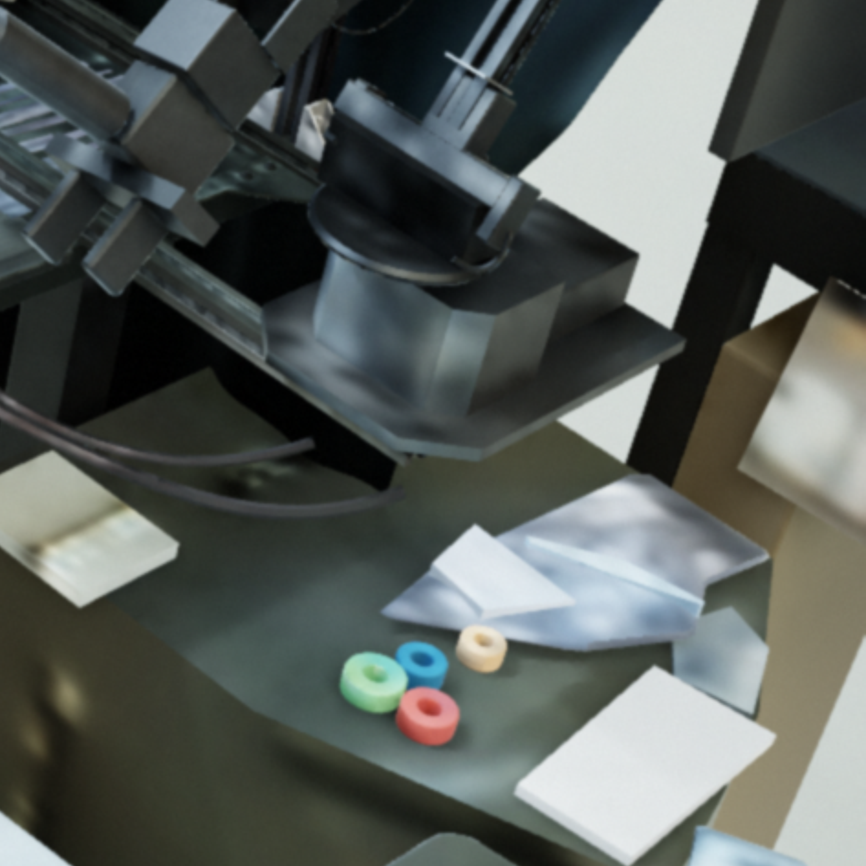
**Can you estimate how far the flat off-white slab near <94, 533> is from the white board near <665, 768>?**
Roughly 37 centimetres in a straight line.

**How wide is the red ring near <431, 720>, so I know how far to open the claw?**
Around 3 centimetres across.

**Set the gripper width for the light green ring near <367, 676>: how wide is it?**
I'd put it at 4 centimetres.

